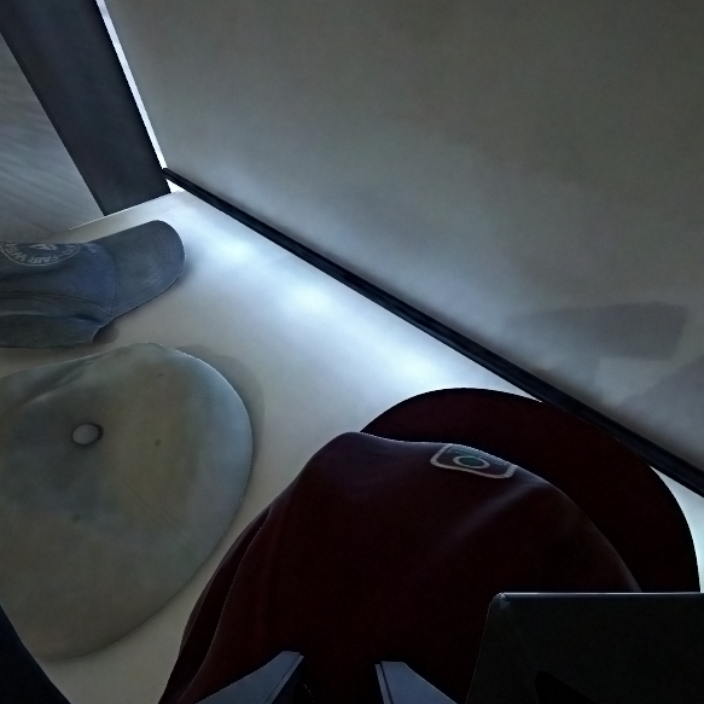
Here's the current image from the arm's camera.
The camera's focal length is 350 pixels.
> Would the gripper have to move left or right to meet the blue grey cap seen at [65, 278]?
left
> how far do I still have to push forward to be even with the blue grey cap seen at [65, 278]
0.282 m
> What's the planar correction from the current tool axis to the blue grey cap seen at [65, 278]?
left: 0.300 m, up: 0.100 m
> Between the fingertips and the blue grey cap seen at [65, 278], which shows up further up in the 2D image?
the blue grey cap seen at [65, 278]
